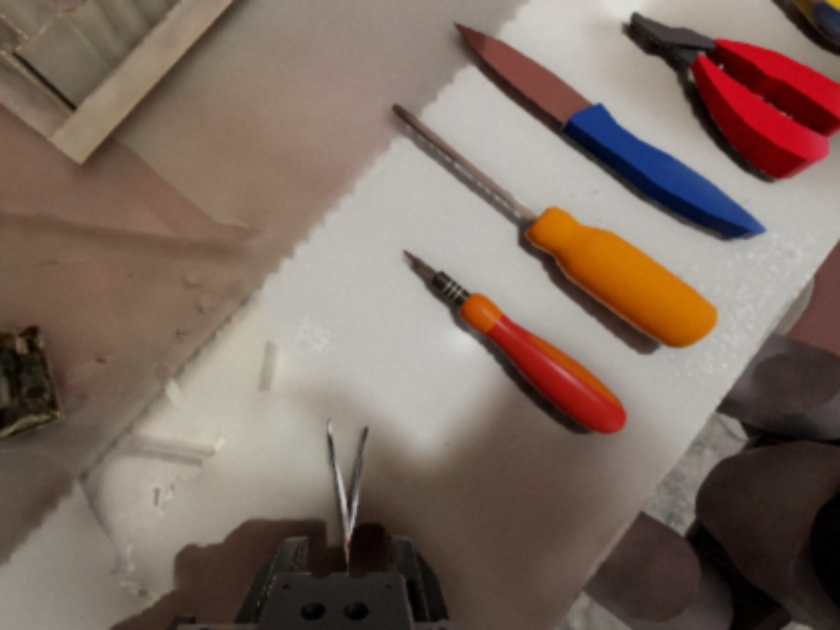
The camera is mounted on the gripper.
the metal tweezers left/right from fingers (mm; count right as positive) ... -6
gripper-frame vertical shift to the metal tweezers (mm; positive means up) ... +39
left-right and up-down from the tool axis to the red handled pliers at pixel (771,137) (mm; use signs: + is right and up) ... (+221, +202)
